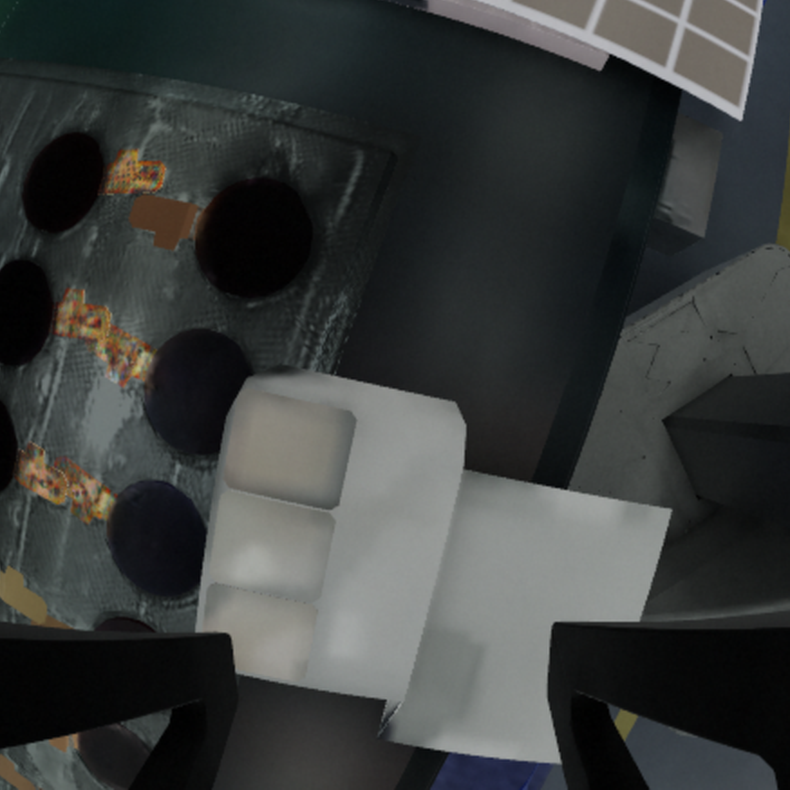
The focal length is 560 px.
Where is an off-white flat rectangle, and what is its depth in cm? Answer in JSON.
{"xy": [407, 588], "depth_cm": 14.6}
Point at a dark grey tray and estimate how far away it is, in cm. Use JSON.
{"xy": [82, 588], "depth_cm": 16.8}
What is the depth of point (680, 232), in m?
0.194
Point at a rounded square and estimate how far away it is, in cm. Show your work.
Location: (277, 431)
Endpoints: (230, 436), (348, 462)
Size in pixels = √((348 - 230)² + (462 - 436)²) = 121 px
Actual size ≈ 3.2 cm
Depth = focal length × actual size / size in pixels = 560 × 3.2 / 121 = 14.8 cm
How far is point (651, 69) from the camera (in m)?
0.173
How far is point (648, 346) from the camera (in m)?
0.660
